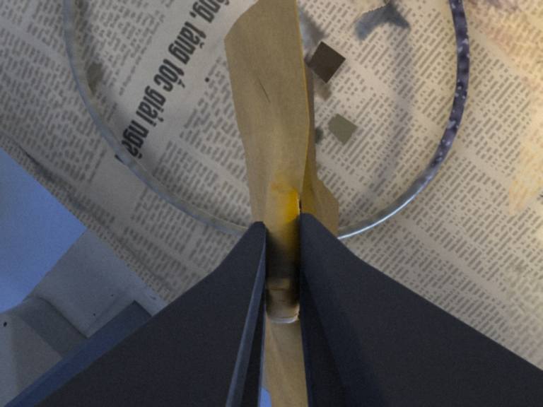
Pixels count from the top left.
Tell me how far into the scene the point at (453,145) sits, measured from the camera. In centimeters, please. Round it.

From the lens, the point at (453,145) is about 27 cm away.

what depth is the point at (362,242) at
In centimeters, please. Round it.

The distance between the lens and the point at (362,242) is 29 cm.

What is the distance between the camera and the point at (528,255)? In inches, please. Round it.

Relative to the camera, the point at (528,255) sits at a depth of 11 in.

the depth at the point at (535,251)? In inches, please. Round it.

From where the picture was taken, the point at (535,251) is about 11 in away.

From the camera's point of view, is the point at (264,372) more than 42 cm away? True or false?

false

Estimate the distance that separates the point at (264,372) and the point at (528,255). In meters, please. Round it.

Straight-line distance, the point at (264,372) to the point at (528,255): 0.19 m.

